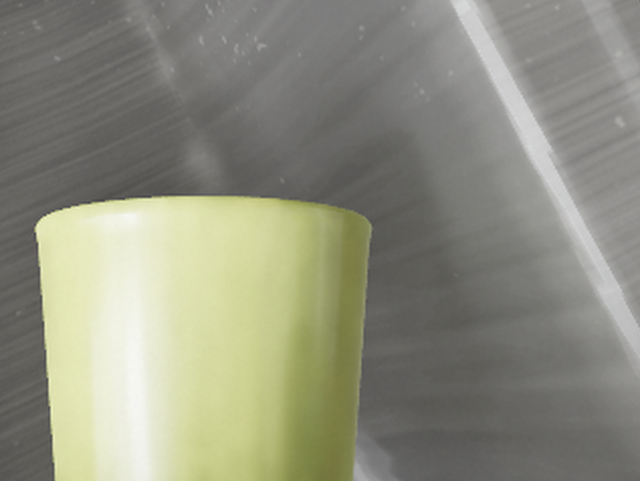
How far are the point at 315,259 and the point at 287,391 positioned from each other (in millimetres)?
28

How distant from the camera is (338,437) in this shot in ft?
0.590

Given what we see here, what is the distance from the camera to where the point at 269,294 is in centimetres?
16.8

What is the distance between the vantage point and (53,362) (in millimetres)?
179

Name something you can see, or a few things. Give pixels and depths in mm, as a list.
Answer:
- yellow-green cup (265, 294): 167 mm

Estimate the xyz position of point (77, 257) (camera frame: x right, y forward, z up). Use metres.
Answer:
(-0.051, 0.171, -0.004)

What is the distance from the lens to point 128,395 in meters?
0.164

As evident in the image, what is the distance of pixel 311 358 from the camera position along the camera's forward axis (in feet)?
0.568

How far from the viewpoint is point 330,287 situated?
0.178 m

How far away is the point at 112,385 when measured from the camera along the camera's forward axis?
6.49 inches

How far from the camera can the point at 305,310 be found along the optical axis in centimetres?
17.3

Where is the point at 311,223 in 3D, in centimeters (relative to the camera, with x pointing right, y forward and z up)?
(-0.2, 17.4, 0.3)
